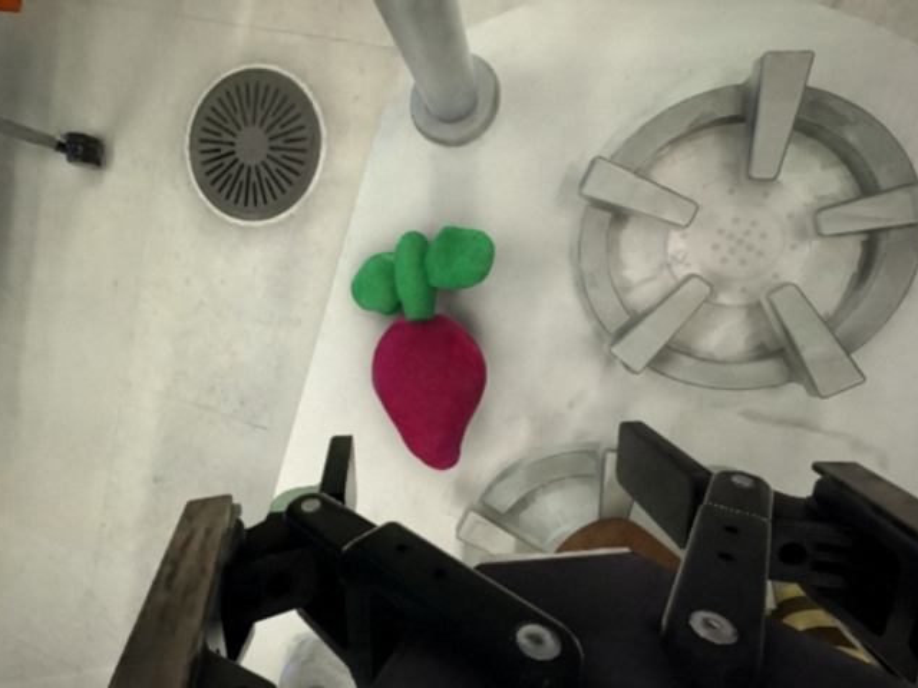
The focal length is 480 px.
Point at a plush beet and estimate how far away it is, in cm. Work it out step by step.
Location: (438, 390)
Endpoints: (412, 455), (424, 235)
Apparent span = √((424 - 412)² + (455 - 235)²) = 220 px
Real span ≈ 10.4 cm
Distance from the camera = focal length × real span / apparent span = 480 × 10.4 / 220 = 22.7 cm
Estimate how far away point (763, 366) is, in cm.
20.9
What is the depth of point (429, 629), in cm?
7.5
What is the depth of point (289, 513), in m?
0.107
